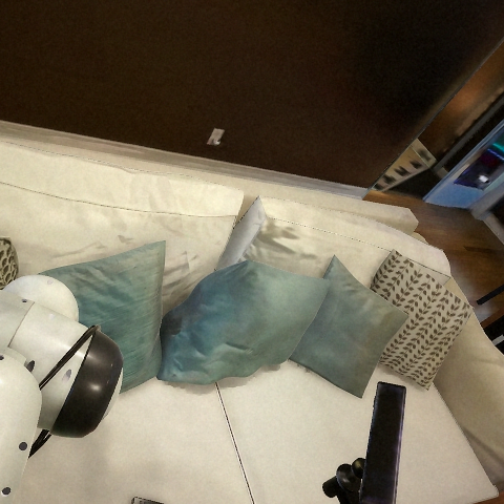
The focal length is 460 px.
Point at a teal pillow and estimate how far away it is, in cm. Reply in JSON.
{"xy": [232, 323], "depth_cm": 124.0}
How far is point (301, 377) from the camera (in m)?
1.512
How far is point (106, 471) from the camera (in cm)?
105.2
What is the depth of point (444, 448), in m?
1.555
